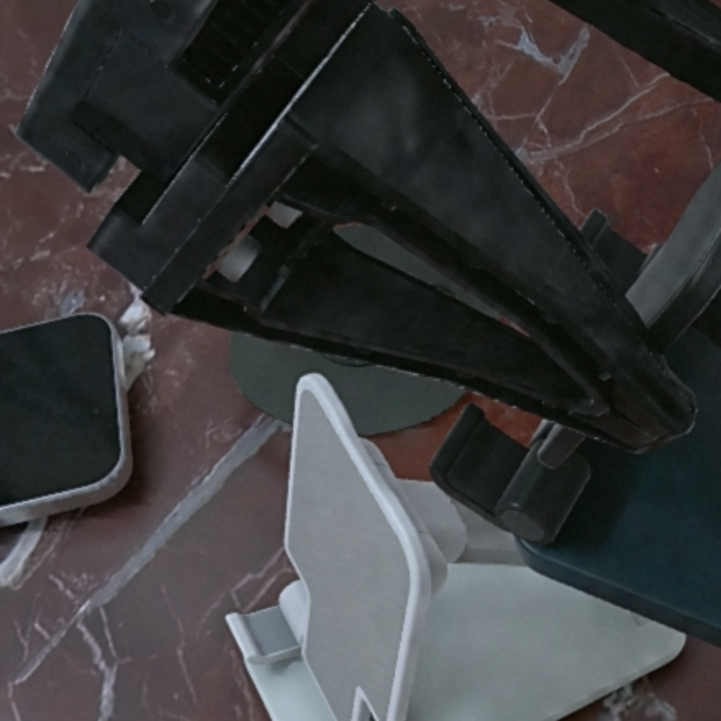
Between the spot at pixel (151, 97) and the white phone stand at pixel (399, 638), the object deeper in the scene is the white phone stand at pixel (399, 638).
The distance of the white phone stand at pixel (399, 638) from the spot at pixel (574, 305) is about 150 mm.
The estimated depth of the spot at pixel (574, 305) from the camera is 212 mm.
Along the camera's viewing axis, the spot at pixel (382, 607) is 349 mm out.
